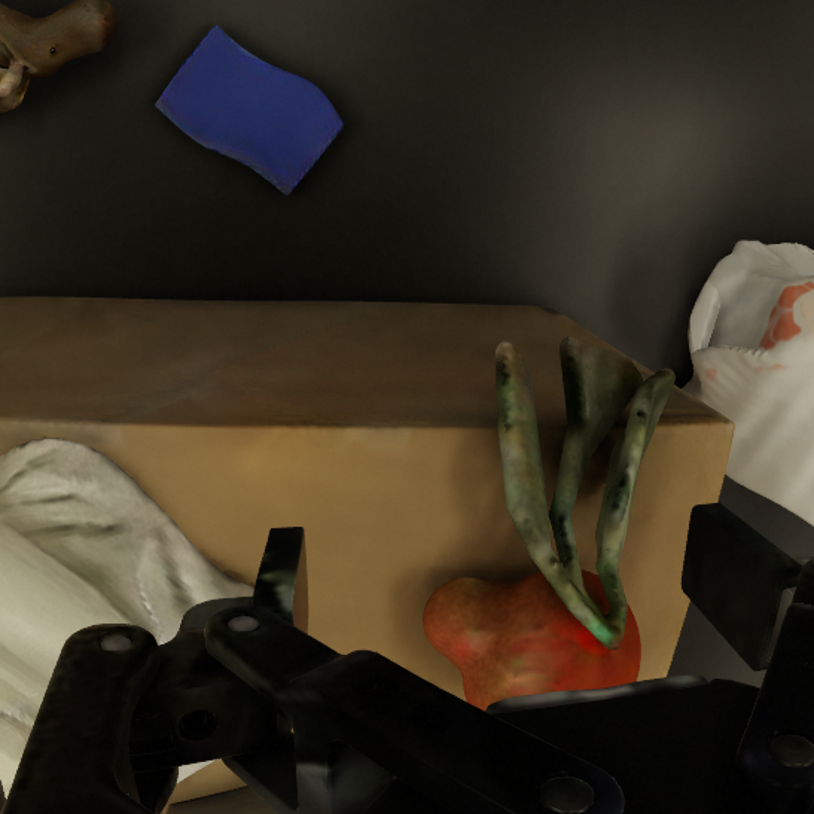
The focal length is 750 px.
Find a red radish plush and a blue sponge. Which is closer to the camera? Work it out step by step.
Red radish plush: pixel (576, 616), depth: about 26.1 cm
Blue sponge: pixel (265, 115), depth: about 49.1 cm
Depths: 26.1 < 49.1
Answer: red radish plush
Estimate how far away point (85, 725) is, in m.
0.08
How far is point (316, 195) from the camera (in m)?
0.53
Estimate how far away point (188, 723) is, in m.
0.10
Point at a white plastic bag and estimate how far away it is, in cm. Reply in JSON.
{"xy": [808, 378], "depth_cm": 42.3}
